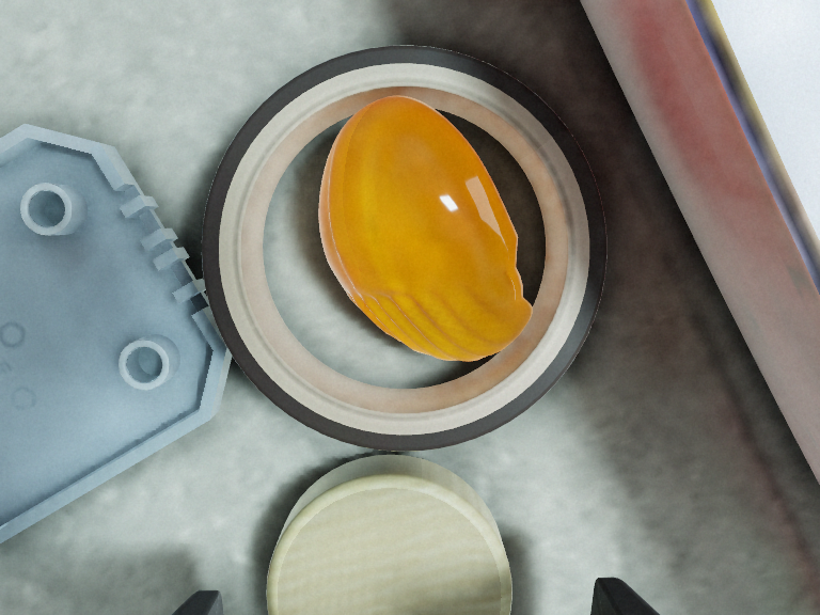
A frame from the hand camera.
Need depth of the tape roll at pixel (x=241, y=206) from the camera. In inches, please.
4.2 in
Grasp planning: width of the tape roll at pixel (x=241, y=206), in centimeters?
4.9 cm
